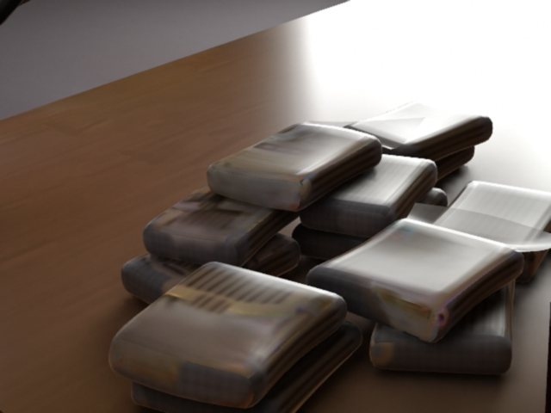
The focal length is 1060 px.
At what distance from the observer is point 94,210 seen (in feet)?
1.884

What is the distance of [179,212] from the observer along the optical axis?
0.487 metres

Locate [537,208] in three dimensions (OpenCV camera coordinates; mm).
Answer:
(125, 1, 503)

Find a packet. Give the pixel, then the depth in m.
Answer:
(466, 266), 0.423 m

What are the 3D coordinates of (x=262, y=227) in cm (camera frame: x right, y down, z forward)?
(-0.6, 0.9, 47.5)

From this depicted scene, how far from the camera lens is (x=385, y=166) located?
52.0cm

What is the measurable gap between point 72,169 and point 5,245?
0.326ft

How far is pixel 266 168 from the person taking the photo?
48.7 centimetres

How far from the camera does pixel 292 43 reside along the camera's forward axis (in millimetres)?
838

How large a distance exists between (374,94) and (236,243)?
28.5cm

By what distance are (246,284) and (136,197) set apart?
181 mm

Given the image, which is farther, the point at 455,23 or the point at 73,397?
the point at 455,23

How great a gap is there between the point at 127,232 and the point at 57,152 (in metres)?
0.133

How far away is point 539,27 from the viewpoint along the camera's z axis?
0.834 metres

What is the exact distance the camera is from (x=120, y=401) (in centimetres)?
41.0

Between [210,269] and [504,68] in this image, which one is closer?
[210,269]

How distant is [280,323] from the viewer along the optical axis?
1.293ft

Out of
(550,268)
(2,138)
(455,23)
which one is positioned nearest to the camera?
(550,268)
